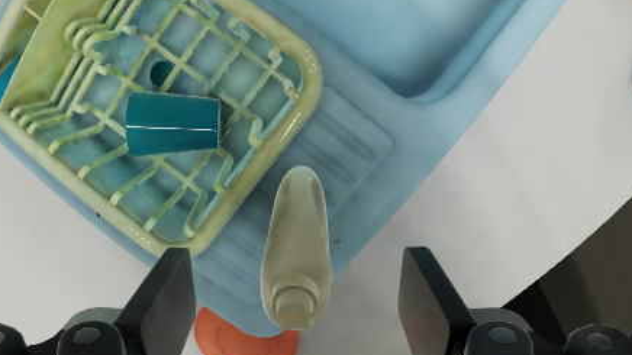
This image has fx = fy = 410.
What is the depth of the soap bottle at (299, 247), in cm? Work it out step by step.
Physical size ≈ 2.4 cm
Endpoints: (265, 247), (328, 247)
Size in pixels = 328 - 265 = 63 px
Distance from the camera = focal length * physical size / size in pixels = 410 * 2.4 / 63 = 15.6 cm
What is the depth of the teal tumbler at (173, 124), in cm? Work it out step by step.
Physical size ≈ 3.5 cm
Endpoints: (173, 94), (173, 153)
Size in pixels = 153 - 94 = 59 px
Distance from the camera = focal length * physical size / size in pixels = 410 * 3.5 / 59 = 24.3 cm
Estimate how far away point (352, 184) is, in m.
0.211
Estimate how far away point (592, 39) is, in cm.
27.6
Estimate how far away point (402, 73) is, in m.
0.251
